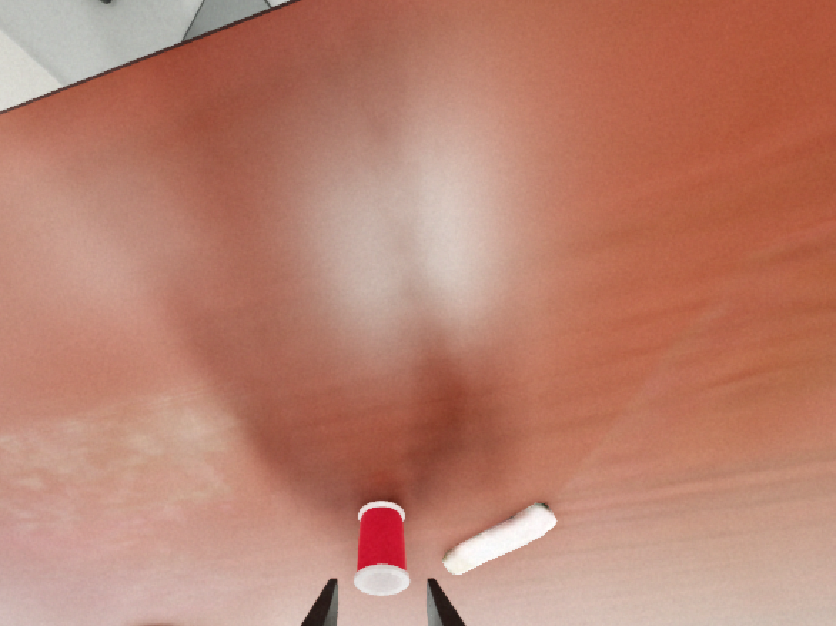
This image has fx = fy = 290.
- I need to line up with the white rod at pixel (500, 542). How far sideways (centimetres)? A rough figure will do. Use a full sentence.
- Taken left-right from the claw, the white rod at pixel (500, 542) is located 6 centimetres to the right.
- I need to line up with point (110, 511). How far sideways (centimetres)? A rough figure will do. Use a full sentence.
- Taken left-right from the claw, point (110, 511) is located 13 centimetres to the left.
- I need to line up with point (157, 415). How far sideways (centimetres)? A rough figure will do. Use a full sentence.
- Taken left-right from the claw, point (157, 415) is located 9 centimetres to the left.
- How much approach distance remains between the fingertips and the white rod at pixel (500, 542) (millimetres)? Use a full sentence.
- The approach-axis offset between the TCP and the white rod at pixel (500, 542) is 29 millimetres.
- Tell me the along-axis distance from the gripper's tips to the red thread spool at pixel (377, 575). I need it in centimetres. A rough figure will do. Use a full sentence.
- In the gripper's forward direction, the gap from the tips to the red thread spool at pixel (377, 575) measures 1 centimetre.
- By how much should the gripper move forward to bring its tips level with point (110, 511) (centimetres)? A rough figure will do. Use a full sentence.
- Depth-wise, along the approach, point (110, 511) lies in front of the fingers by 3 centimetres.
